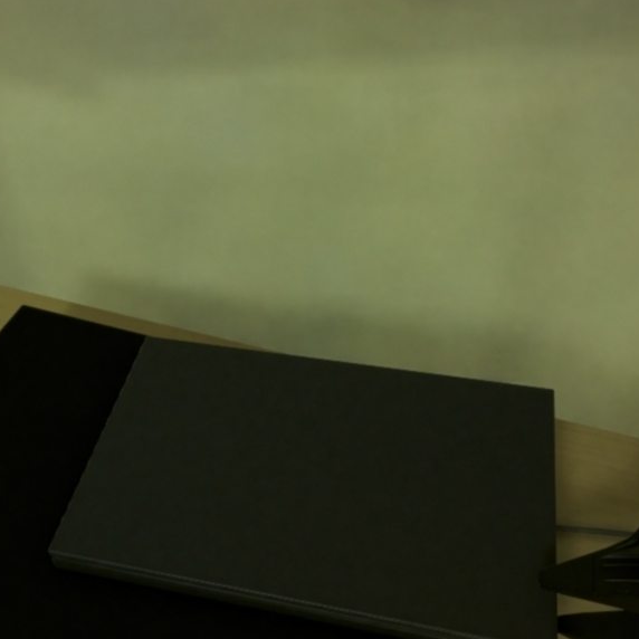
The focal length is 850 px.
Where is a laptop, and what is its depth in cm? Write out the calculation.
Pixel: (448, 525)
Endpoints: (100, 436), (556, 529)
Size in pixels = sqrt((556 - 100)^2 + (529 - 436)^2) = 465 px
Real size: about 33.8 cm
Distance = focal length * real size / size in pixels = 850 * 33.8 / 465 = 61.8 cm
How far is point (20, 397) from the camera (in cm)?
73.8
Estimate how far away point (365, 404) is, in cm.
67.1
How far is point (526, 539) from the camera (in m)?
0.57
